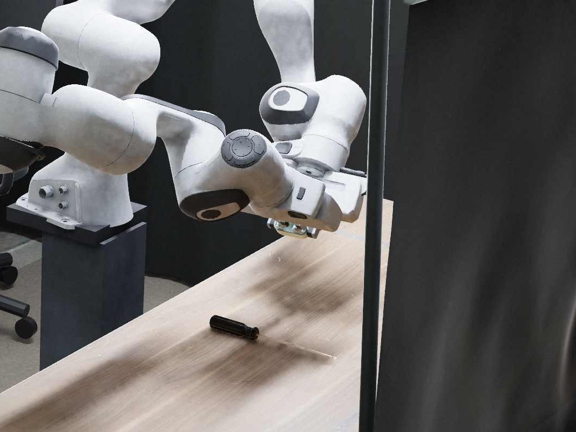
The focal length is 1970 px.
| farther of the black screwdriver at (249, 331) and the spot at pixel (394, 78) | The spot at pixel (394, 78) |
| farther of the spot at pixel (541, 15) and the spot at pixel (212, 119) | The spot at pixel (212, 119) |
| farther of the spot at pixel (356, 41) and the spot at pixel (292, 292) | The spot at pixel (356, 41) |
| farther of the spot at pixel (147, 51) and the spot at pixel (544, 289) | The spot at pixel (147, 51) |
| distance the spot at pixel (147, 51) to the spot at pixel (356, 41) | 174 centimeters |
